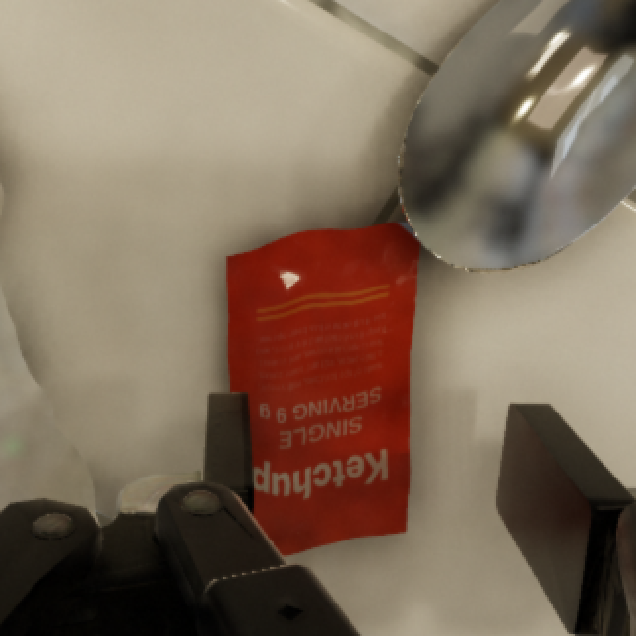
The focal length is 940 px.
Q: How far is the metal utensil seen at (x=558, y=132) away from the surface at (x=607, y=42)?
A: 0.018 m.
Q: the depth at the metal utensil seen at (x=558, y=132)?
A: 0.174 m.
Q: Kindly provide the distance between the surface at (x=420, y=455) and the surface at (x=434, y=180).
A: 0.062 m.
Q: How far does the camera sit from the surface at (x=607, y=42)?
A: 0.173 m.
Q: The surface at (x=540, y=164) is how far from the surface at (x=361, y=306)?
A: 0.041 m.
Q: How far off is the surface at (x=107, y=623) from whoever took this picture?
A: 0.112 m.
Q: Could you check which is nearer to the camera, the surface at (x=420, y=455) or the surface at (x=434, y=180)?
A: The surface at (x=434, y=180).
